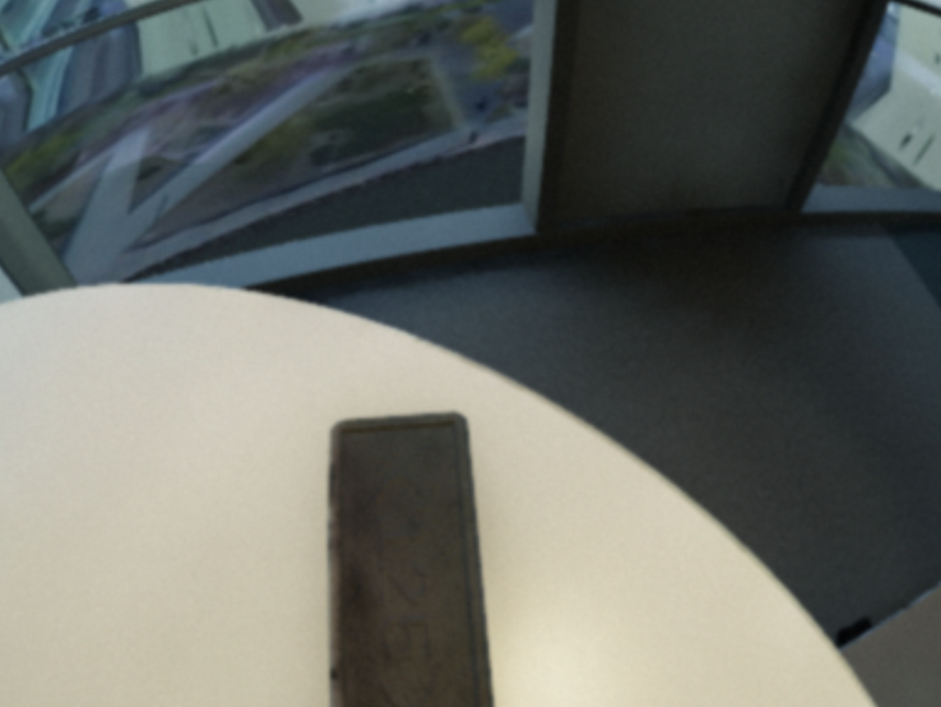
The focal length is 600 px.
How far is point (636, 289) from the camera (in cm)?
169.7
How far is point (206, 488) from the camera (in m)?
0.237
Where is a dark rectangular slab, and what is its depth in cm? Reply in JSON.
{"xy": [424, 529], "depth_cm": 19.4}
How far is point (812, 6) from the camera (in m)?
1.099
